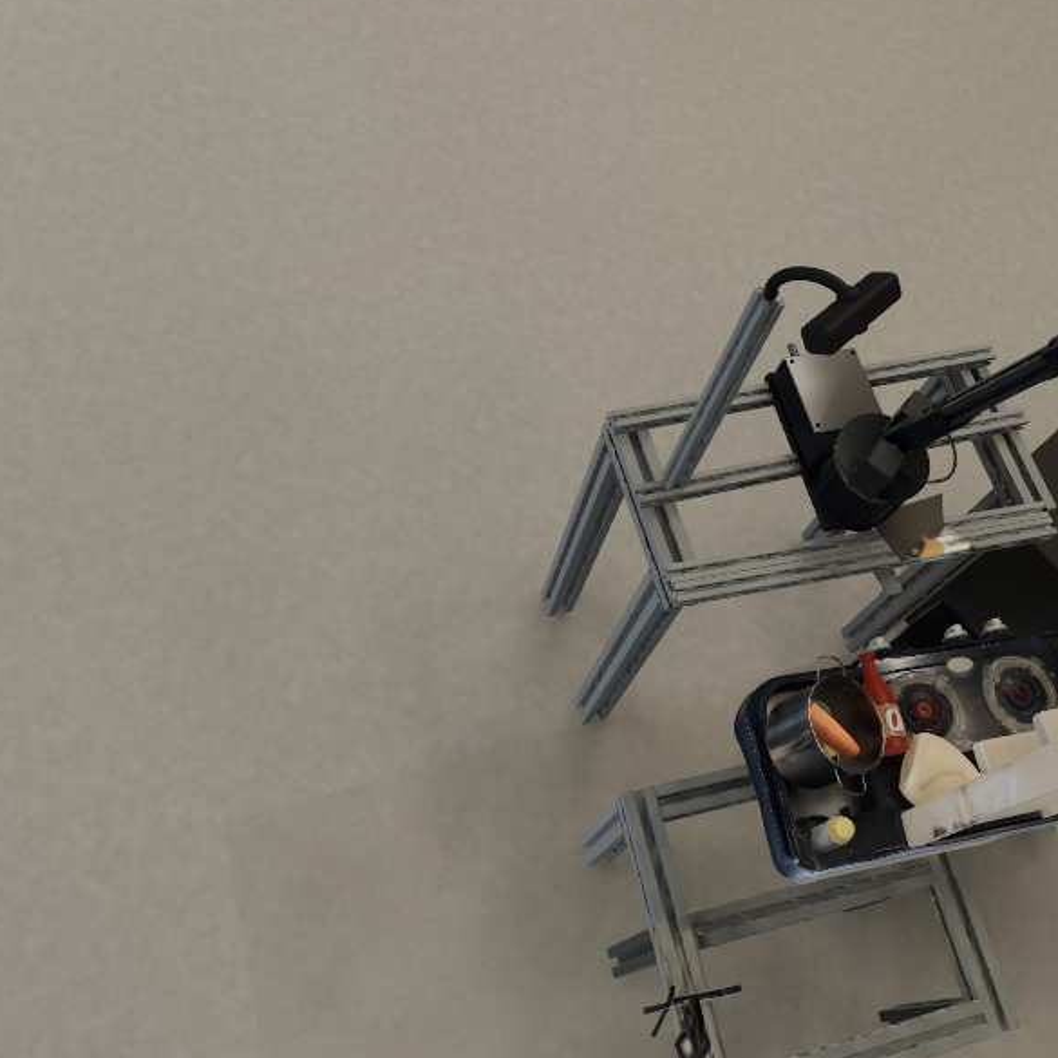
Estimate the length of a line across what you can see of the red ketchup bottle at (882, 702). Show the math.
Actual span ≈ 10.3 cm
Edges: (867, 653), (898, 753)
Apparent span = √((898 - 867)² + (753 - 653)²) = 105 px
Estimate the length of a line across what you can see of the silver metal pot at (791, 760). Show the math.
Actual span ≈ 11.2 cm
Edges: (790, 781), (869, 695)
Apparent span = √((869 - 790)² + (781 - 695)²) = 117 px
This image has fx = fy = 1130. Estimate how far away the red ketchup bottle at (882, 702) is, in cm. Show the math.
Depth = focal length × actual span / apparent span = 1130 × 10.3 / 105 = 110.8 cm
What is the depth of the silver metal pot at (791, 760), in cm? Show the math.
Depth = focal length × actual span / apparent span = 1130 × 11.2 / 117 = 108.2 cm
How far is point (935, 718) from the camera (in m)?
1.114
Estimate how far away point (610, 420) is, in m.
1.197
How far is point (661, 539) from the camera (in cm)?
115.6
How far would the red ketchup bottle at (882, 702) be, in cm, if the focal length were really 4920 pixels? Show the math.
Depth = focal length × actual span / apparent span = 4920 × 10.3 / 105 = 482.6 cm
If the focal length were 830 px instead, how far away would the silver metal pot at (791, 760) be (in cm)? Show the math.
Depth = focal length × actual span / apparent span = 830 × 11.2 / 117 = 79.5 cm
